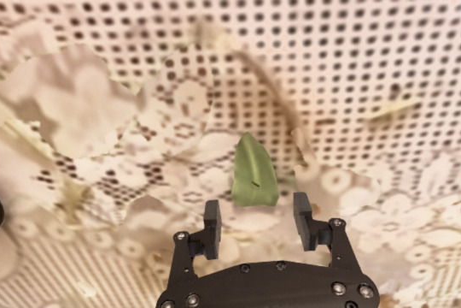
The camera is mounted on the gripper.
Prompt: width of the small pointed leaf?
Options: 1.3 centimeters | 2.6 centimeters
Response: 2.6 centimeters

